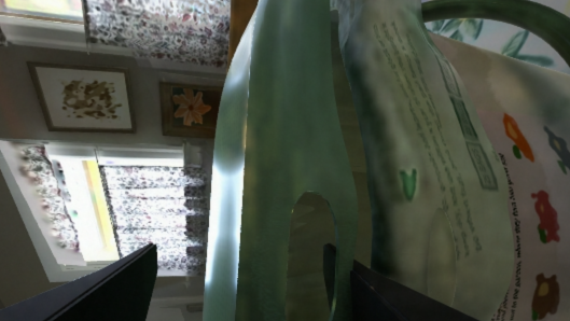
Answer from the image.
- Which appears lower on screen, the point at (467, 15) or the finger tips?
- In the camera image, the finger tips appear lower than the point at (467, 15).
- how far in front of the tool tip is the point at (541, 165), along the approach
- 30 mm or so.
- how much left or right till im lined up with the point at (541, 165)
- Best guess: 147 mm right.
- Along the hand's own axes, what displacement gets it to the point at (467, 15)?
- Approximately 133 mm right, 125 mm up and 70 mm forward.
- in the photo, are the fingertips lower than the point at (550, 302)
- No.
